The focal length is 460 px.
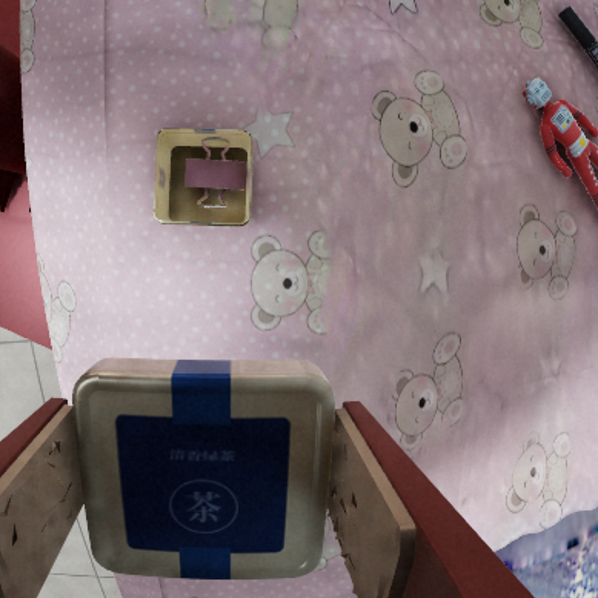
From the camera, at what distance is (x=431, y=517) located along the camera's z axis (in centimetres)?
5.1

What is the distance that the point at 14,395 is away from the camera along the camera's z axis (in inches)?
31.39

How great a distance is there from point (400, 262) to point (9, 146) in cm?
39.4

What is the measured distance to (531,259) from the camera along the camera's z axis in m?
0.285

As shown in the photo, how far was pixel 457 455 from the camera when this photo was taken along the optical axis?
0.990 feet

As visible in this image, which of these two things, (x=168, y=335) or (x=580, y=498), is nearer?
(x=168, y=335)

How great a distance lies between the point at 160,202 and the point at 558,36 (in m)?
0.310

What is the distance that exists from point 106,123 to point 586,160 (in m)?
0.313

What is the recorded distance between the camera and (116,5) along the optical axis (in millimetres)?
225

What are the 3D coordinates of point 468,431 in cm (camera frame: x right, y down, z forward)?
(11.8, 9.3, 29.9)

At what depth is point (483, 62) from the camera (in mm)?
264

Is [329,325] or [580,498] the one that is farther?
[580,498]

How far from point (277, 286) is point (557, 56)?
0.263 meters

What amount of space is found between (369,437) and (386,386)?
22.0 centimetres

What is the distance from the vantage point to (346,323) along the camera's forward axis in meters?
0.275

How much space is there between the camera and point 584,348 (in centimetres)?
31.0

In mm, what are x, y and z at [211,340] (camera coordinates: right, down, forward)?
(-51, 25, 267)

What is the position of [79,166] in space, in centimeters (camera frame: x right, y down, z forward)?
(-12.8, -7.6, 24.0)

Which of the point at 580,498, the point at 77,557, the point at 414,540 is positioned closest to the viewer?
the point at 414,540

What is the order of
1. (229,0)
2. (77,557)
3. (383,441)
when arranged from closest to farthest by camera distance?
1. (383,441)
2. (229,0)
3. (77,557)

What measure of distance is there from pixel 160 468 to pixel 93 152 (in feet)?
0.722

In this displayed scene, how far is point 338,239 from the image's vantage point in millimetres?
266

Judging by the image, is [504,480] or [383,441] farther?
[504,480]
